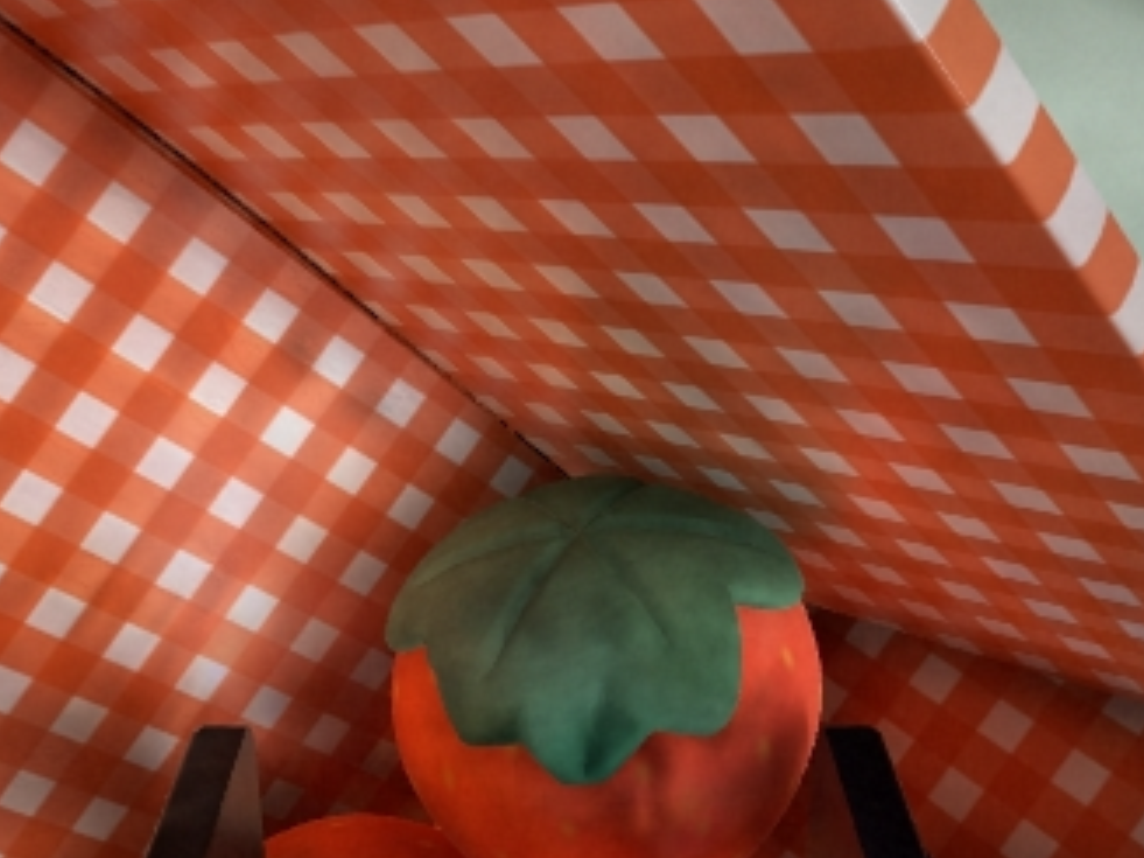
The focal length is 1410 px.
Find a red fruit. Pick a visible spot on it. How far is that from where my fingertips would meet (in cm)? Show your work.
Where the fingertips would meet: at (536, 768), depth ≈ 16.7 cm
Red fruit: at (540, 719), depth ≈ 15.0 cm
Forward = object depth - fingertip depth = 15.0 - 16.7 = -1.7 cm
Right of the fingertips ≈ 0.0 cm
Down from the fingertips ≈ -0.9 cm
Total distance = √(forward² + right² + down²) = √((-1.7)² + 0.0² + (-0.9)²) = 1.9 cm
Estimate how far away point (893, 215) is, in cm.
8.8
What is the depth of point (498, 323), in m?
0.15
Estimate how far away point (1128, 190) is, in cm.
24.5
